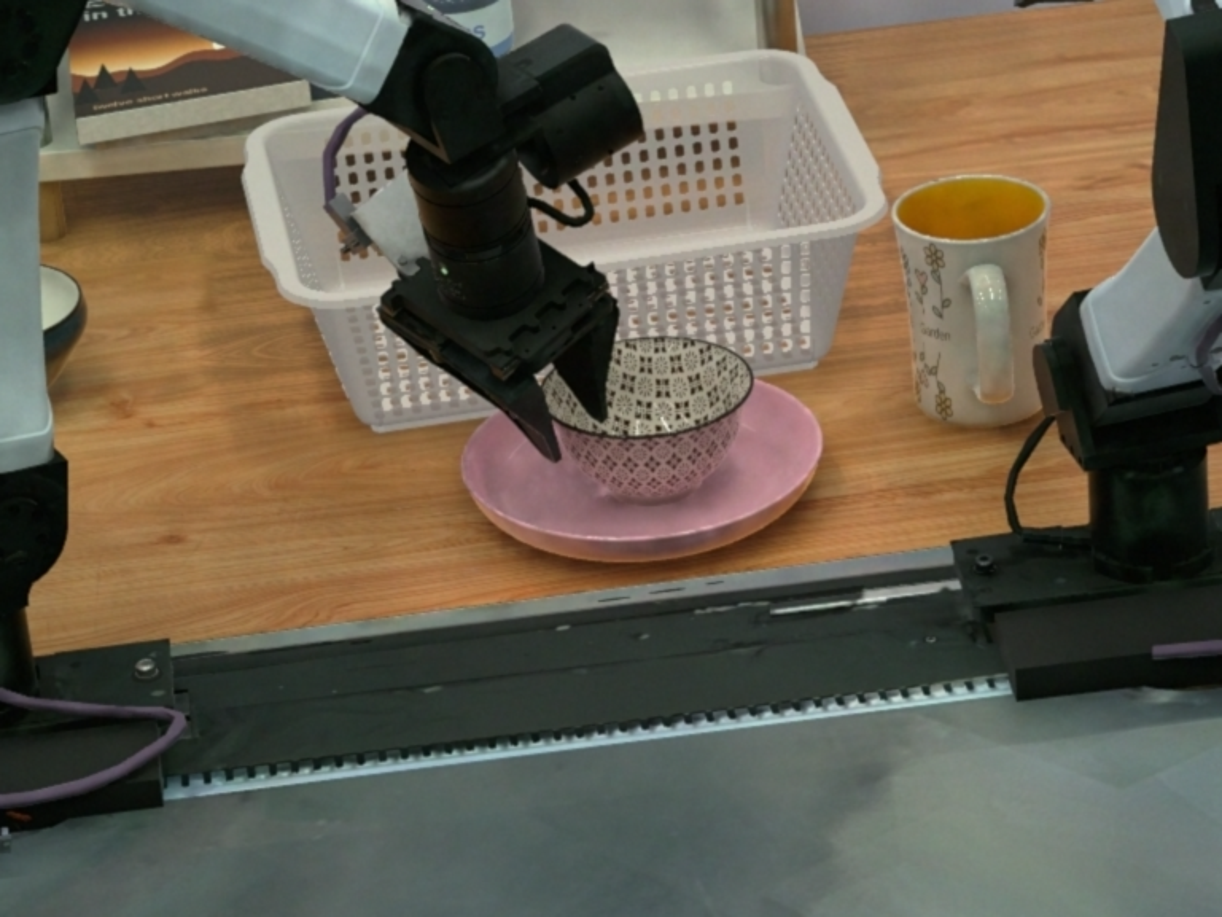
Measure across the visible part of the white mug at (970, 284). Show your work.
Real size ≈ 14.3 cm
Edge pixels: (970, 175), (970, 428)
Apparent size = 428 - 175 = 253 px
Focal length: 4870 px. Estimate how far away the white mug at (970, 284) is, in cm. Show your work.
Distance = focal length × real size / apparent size = 4870 × 14.3 / 253 = 275.3 cm
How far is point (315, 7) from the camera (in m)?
2.401
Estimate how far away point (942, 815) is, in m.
2.360
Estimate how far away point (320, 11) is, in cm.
240.3
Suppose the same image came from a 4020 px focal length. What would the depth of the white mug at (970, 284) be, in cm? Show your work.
Distance = focal length × real size / apparent size = 4020 × 14.3 / 253 = 227.2 cm
